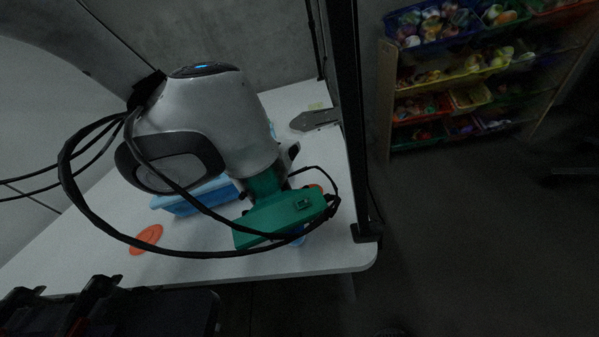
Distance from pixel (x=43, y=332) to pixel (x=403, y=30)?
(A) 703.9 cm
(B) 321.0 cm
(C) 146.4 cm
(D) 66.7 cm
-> C
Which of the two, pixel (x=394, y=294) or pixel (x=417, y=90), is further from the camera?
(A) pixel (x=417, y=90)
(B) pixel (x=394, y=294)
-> A
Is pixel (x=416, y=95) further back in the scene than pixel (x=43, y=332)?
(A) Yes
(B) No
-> A
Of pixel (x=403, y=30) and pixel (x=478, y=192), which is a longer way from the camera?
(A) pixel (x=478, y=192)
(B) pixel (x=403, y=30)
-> A
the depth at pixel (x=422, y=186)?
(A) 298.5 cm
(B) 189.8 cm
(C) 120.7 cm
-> C
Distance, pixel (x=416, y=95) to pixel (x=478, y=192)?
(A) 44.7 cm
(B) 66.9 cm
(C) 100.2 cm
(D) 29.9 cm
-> B
